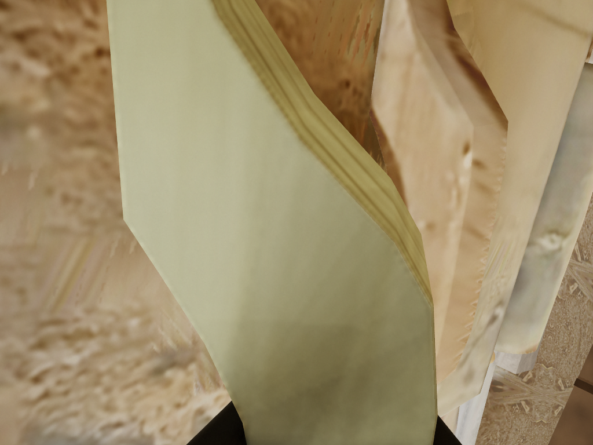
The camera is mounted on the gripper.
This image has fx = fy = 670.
Need to know how much deeper point [537, 316] is than point [355, 401]. Tell me briefly.
Around 29.0cm, I think.

How far is point [218, 323] from where the picture was taken? Answer in a sentence.
It's 8.0cm away.

i need the depth for point [349, 310]
Answer in a sentence.
It's 7.8cm away.

Distance from point [296, 397] to point [349, 310]? Tell me briefly.
Estimated: 1.5cm.

How far off is point [245, 360] from whoever took this picture? Answer in a sentence.
I'd say 8.2cm.

Is point [215, 427] out past 20cm from the camera?
No.

Compute the depth of point [296, 397] in camera coordinates. Tell me briefly.
Approximately 8.4cm.

